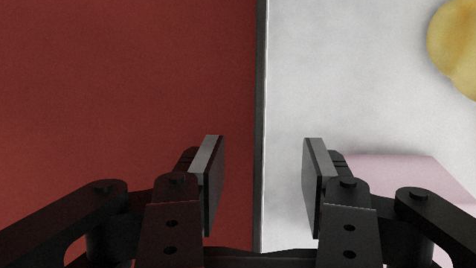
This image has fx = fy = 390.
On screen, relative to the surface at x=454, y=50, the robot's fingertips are lower.
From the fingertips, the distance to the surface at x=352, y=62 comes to 7.1 centimetres.
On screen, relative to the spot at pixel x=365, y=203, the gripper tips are higher.
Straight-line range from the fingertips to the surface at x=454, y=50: 9.5 centimetres.
